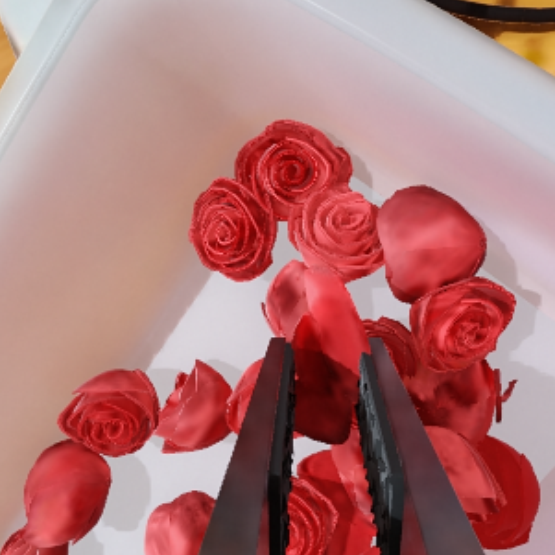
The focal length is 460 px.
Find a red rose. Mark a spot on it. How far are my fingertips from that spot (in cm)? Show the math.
Where the fingertips would meet: pixel (325, 379), depth ~ 12.5 cm
Red rose: pixel (236, 251), depth ~ 15.3 cm
Ahead = object depth - fingertip depth = 15.3 - 12.5 = 2.8 cm
Right of the fingertips ~ -2.9 cm
Down from the fingertips ~ -3.5 cm
Total distance = sqrt(ahead**2 + right**2 + down**2) = sqrt(2.8**2 + (-2.9)**2 + (-3.5)**2) = 5.3 cm
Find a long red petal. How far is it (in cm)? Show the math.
Pixel: (334, 319)
Edges: (293, 348), (359, 361)
Size in pixels = sqrt((359 - 293)**2 + (361 - 348)**2) = 67 px
Actual size ~ 1.8 cm
Depth = focal length * actual size / size in pixels = 460 * 1.8 / 67 = 12.4 cm
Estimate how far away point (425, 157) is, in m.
0.12
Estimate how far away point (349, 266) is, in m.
0.14
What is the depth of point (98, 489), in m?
0.17
